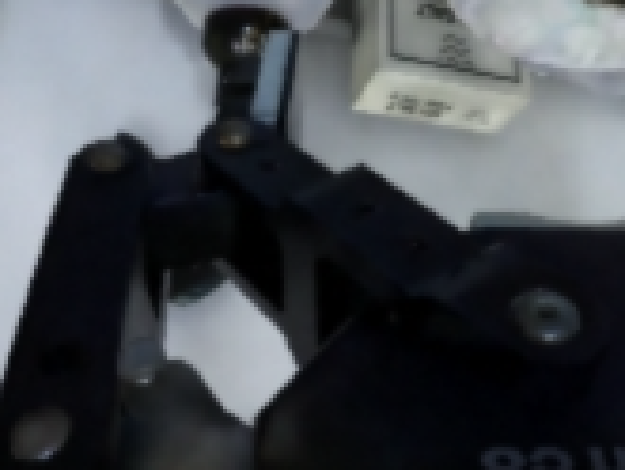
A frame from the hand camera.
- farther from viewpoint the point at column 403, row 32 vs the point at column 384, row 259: the point at column 403, row 32
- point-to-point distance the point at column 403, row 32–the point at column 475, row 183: 4.8 inches
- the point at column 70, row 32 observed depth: 17.9 inches
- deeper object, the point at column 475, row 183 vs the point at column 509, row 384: the point at column 475, row 183
